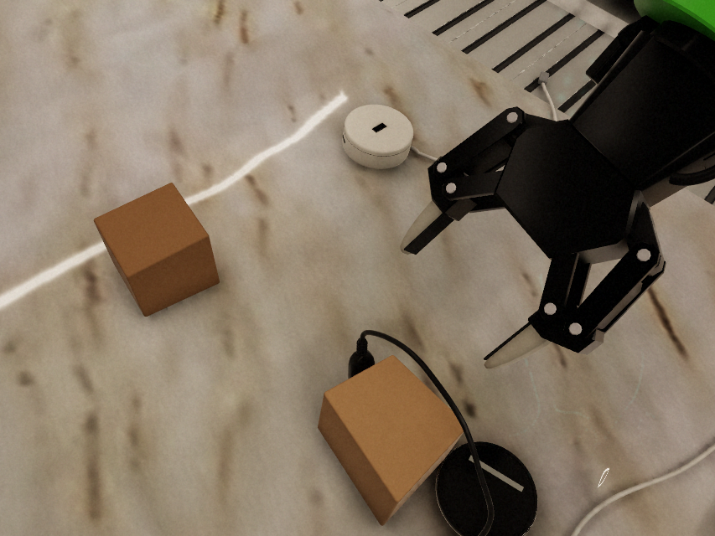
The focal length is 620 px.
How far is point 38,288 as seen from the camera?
424mm

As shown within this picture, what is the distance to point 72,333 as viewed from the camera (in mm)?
407

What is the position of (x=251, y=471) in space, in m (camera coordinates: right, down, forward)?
(-0.064, 0.122, 0.370)

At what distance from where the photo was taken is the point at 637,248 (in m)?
0.306

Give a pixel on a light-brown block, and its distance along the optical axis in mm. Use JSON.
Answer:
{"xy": [355, 422], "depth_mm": 339}

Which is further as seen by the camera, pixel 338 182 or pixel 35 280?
pixel 338 182

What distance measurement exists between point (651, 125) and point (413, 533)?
257 mm

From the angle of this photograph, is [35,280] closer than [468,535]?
No

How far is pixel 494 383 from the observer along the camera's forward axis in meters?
0.424

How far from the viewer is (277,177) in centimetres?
51.1

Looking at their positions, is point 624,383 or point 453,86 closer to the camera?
point 624,383

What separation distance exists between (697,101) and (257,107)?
37.1 centimetres

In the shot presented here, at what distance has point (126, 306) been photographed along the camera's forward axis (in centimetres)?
42.4

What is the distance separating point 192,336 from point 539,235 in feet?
0.768

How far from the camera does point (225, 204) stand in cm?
48.8

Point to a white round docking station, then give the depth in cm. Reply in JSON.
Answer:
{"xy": [368, 128], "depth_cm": 52.4}

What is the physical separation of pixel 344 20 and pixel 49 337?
17.12 inches

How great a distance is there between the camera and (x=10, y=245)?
1.448 feet

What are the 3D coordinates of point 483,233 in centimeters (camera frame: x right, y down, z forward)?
(10.2, -2.8, 50.3)
